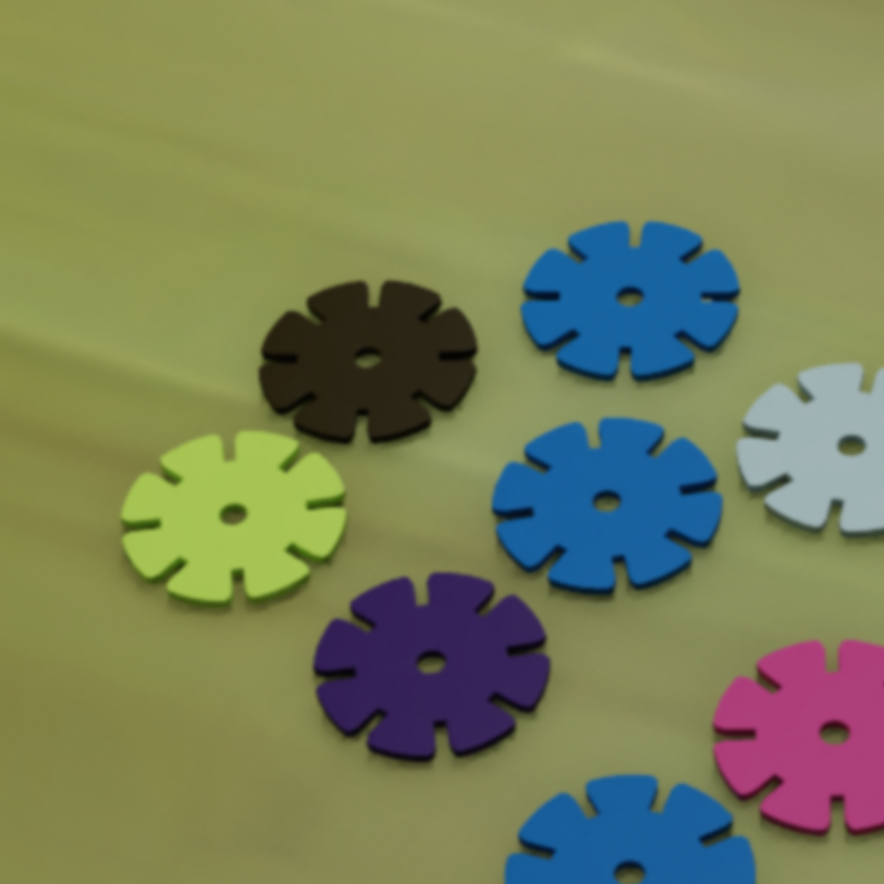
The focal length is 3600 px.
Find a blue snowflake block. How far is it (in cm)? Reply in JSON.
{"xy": [591, 284], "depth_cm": 54.6}
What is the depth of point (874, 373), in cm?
53.2
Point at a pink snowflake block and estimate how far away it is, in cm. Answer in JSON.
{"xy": [819, 765], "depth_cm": 48.4}
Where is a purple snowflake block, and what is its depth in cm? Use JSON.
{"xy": [390, 697], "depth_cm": 49.9}
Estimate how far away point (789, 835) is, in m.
0.480
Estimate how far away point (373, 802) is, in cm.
49.0
